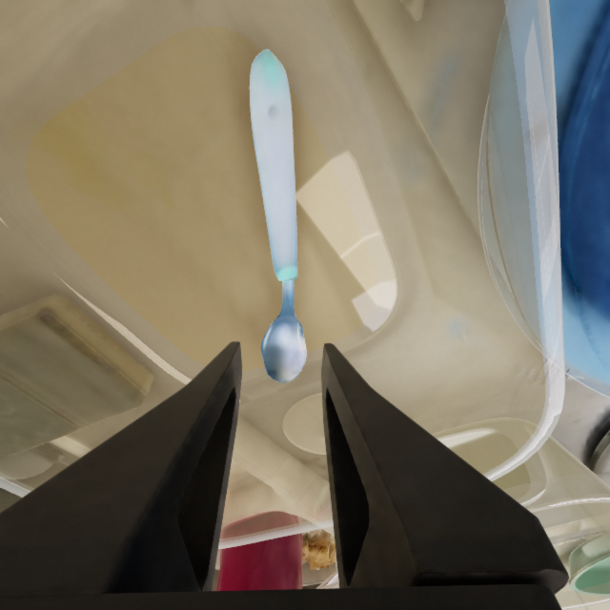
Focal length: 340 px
Prompt: Camera-to-spoon located at [285, 336] range? I need it in inches. Answer in JSON.
Response: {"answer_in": 7.2}

Prompt: Measure the spoon located at [285, 336] to pixel [235, 381], straight line. I need it in inches. Answer in JSON.
Response: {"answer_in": 3.1}

Prompt: What's the straight distance from pixel [598, 447] over to pixel [565, 317]? I need it in inches. Answer in JSON.
Response: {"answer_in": 8.4}

Prompt: Pixel [565, 317] closer than 10 in to the lens? Answer in JSON.
Response: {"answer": true}

Prompt: I want to know how far pixel [313, 580] is from pixel [405, 426]. I need it in inches. Answer in JSON.
Response: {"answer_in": 14.9}

Prompt: From where this photo was taken, how far away is pixel [235, 381]? I need it in inches. Answer in JSON.
Response: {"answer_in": 4.2}

Prompt: In three-dimensional space, how far apart are pixel [290, 596] and pixel [399, 562]? I need it in inches. Answer in JSON.
Response: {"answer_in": 0.7}

Prompt: What distance separates pixel [405, 426] from the camera? I need it in inches. Answer in JSON.
Response: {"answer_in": 2.6}

